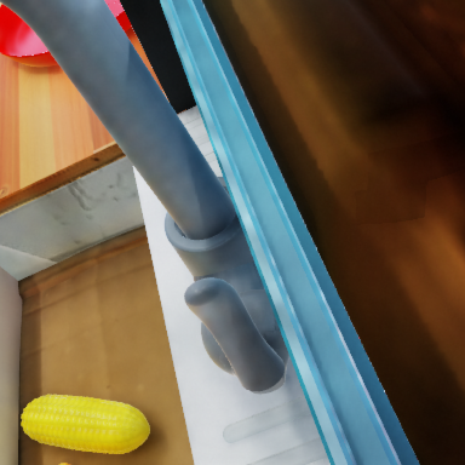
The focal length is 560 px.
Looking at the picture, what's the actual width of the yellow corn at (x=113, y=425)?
3 cm
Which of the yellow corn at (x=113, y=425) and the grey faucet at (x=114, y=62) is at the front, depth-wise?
the grey faucet
